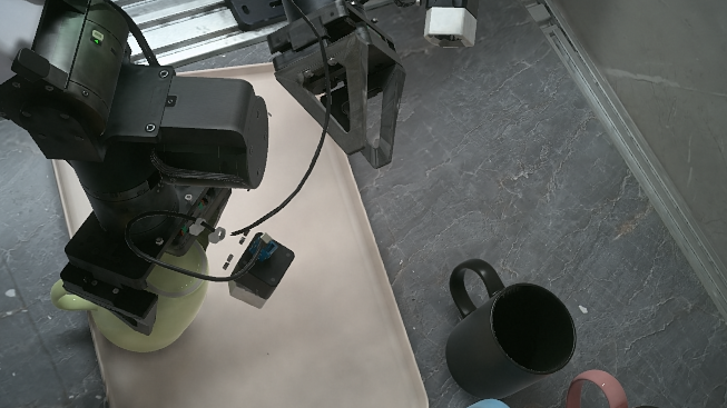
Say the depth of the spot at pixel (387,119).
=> 76 cm
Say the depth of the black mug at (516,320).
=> 93 cm
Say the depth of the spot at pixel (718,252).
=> 114 cm
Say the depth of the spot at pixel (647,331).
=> 101 cm
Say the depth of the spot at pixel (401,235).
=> 96 cm
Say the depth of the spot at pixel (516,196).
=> 103 cm
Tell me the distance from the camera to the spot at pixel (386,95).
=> 76 cm
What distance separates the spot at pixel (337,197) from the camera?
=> 95 cm
